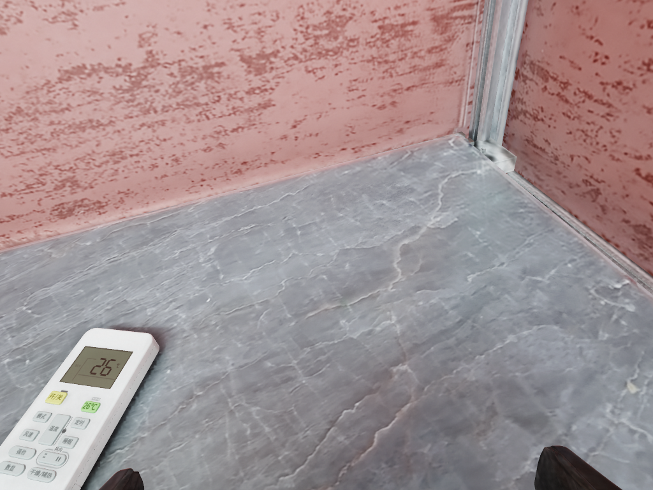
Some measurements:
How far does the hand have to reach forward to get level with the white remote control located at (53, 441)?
100 mm.
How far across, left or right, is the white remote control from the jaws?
153 mm left.
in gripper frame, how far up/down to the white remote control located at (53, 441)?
101 mm down.
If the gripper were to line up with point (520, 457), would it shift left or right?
Right.
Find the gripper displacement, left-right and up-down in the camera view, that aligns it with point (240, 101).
83 mm left / 59 mm up.
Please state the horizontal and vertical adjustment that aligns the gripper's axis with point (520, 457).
97 mm right / 95 mm down.
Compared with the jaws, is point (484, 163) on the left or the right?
Right.
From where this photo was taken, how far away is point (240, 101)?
399 mm.
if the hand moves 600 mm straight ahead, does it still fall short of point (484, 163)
No.
